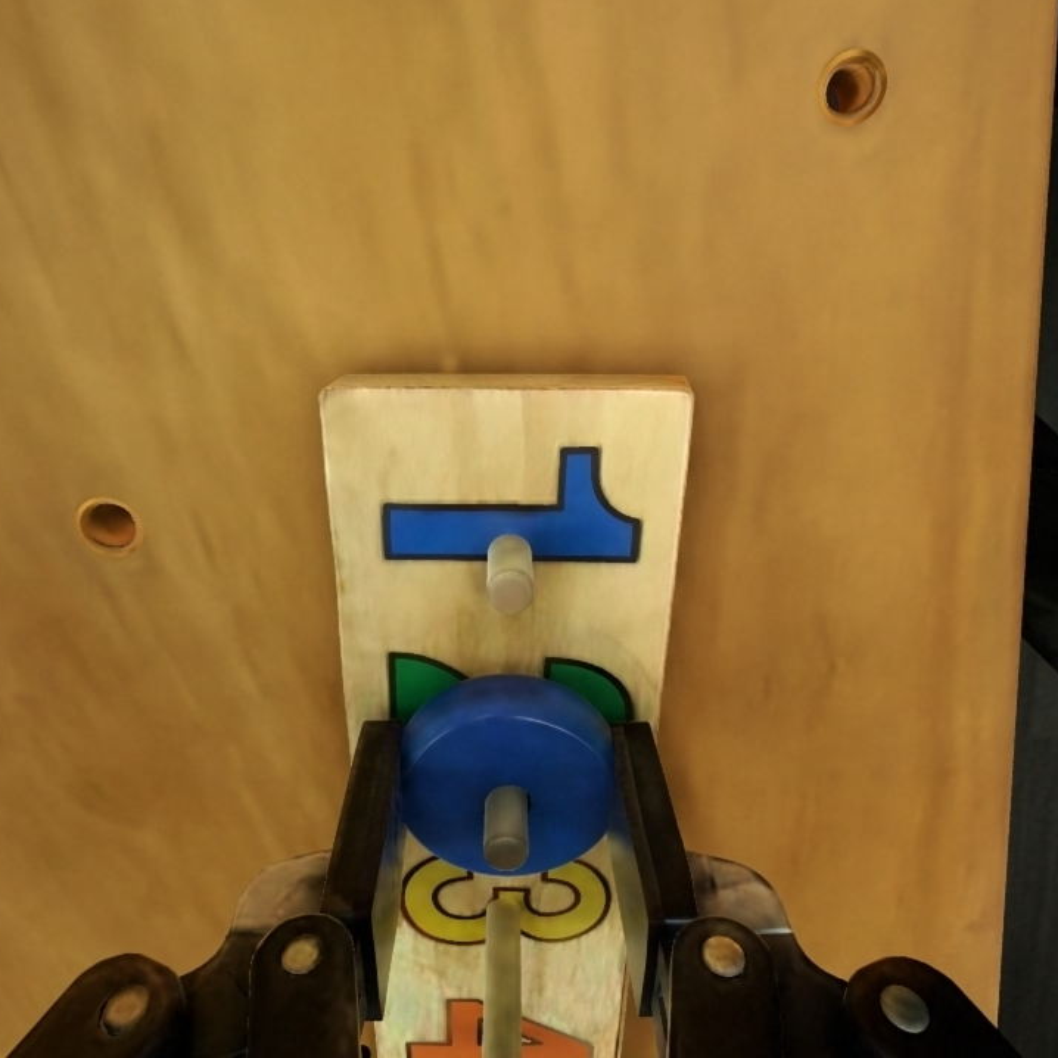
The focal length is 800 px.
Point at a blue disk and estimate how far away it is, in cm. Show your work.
Location: (482, 750)
Edge pixels: (401, 775), (612, 775)
Span in pixels = 612 - 401 = 211 px
True span ≈ 3.4 cm
Depth = focal length · true span / span in pixels = 800 · 3.4 / 211 = 12.9 cm
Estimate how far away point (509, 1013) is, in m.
0.14
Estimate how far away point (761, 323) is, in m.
0.12
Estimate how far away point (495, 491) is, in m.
0.12
